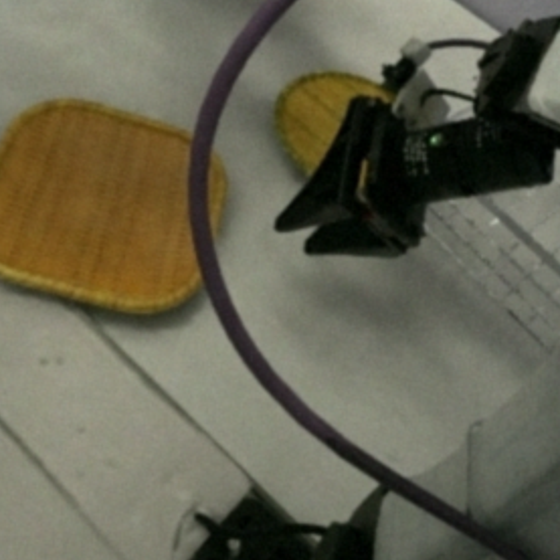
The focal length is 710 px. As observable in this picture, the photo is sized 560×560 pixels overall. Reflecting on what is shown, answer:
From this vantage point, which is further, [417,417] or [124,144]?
[124,144]

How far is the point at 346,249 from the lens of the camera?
0.58m

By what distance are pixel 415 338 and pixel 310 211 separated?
0.17 metres

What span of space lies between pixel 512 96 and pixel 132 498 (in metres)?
0.36

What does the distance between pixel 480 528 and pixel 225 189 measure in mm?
422

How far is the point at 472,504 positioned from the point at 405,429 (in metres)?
0.30

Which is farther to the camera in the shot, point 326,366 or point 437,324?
point 437,324

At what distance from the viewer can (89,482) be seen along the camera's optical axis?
507 mm

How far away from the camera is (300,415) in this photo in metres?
0.26

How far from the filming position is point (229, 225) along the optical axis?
0.66 m

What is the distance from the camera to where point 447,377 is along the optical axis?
645 mm

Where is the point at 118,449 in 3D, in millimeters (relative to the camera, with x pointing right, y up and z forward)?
(-114, -117, 523)

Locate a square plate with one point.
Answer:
[128,249]

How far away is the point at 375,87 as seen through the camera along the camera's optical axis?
0.79 meters

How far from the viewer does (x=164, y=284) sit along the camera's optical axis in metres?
0.59

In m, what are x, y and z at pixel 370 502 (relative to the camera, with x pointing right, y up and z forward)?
(0.050, -0.120, 0.409)

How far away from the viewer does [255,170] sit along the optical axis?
0.70 meters
